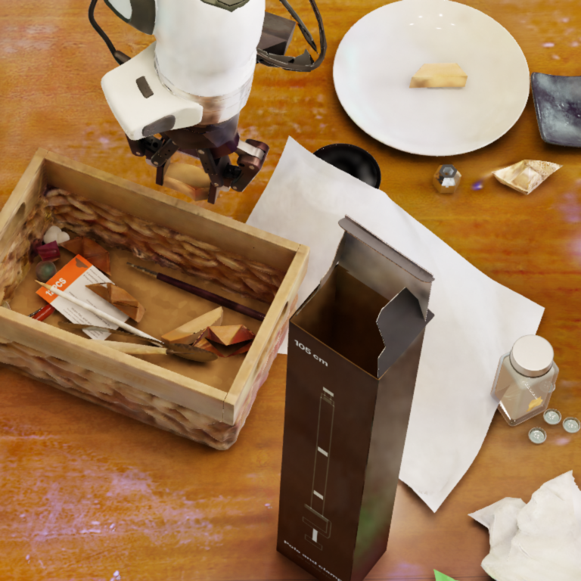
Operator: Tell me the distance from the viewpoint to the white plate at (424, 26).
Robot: 2.17m
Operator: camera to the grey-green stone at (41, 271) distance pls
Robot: 1.97m
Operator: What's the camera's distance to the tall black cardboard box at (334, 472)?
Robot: 1.62m
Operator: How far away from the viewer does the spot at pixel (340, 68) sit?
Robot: 2.12m
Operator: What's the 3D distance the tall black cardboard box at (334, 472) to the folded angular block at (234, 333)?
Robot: 0.34m
